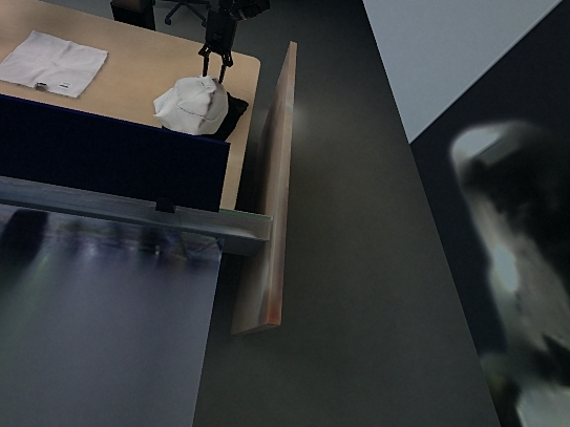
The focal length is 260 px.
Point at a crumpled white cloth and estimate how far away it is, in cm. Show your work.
Position in the image: (201, 94)
Edge pixels: (178, 98), (225, 98)
Apparent size = 225 - 178 = 47 px
Physical size ≈ 17.2 cm
Distance = focal length × physical size / apparent size = 260 × 17.2 / 47 = 95.1 cm
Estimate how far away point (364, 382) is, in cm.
137.4
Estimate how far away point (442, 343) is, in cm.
157.7
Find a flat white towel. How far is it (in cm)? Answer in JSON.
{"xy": [78, 65], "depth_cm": 104.6}
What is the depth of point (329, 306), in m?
1.531
